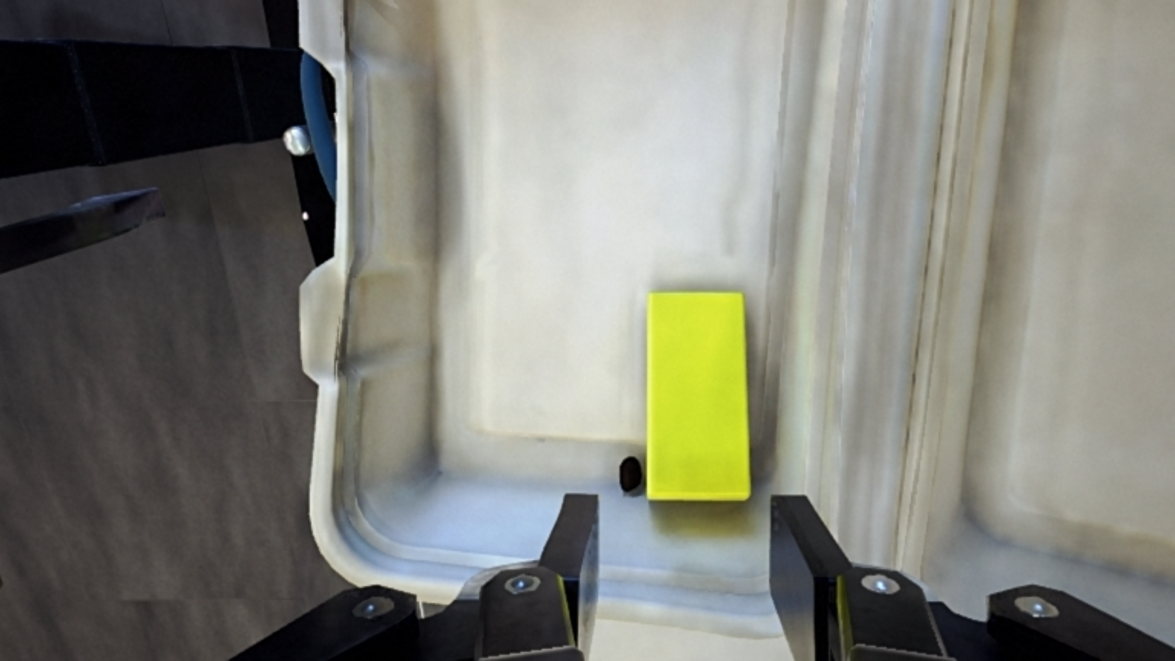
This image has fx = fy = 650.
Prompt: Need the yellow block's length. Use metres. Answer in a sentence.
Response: I'd say 0.059 metres.

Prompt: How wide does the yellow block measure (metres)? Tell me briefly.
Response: Close to 0.029 metres.

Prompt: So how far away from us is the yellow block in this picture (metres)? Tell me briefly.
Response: 0.187 metres from the camera.

